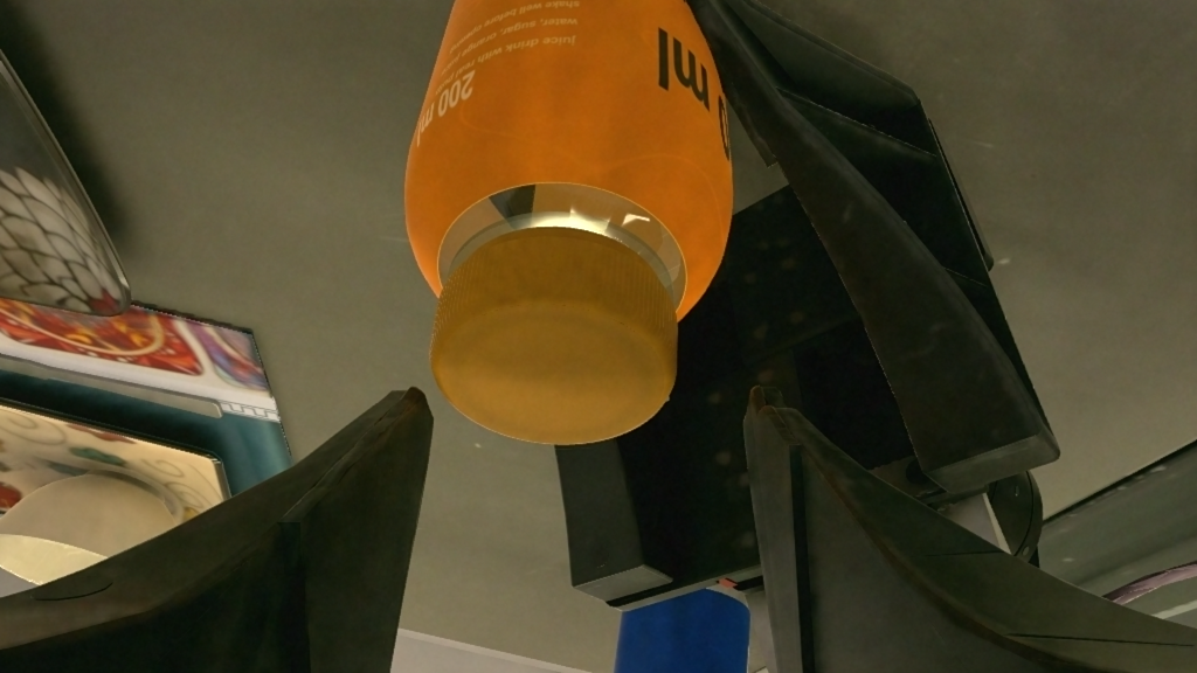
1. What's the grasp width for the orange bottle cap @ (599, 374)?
3.7 centimetres.
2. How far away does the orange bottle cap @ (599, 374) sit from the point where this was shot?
13.2 centimetres.
